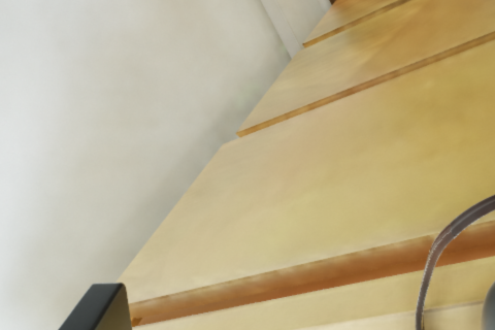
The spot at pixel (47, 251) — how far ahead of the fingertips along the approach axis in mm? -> Approximately 229 millimeters.
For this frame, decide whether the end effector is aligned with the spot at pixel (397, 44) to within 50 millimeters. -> No.
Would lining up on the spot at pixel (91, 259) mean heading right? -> No.
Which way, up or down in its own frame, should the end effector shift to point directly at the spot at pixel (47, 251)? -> Move down.
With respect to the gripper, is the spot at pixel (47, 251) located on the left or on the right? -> Should be left.
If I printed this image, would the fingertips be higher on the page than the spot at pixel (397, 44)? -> No.
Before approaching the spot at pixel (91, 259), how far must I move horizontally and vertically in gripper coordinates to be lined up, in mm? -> Shift 176 millimeters left and 127 millimeters down.
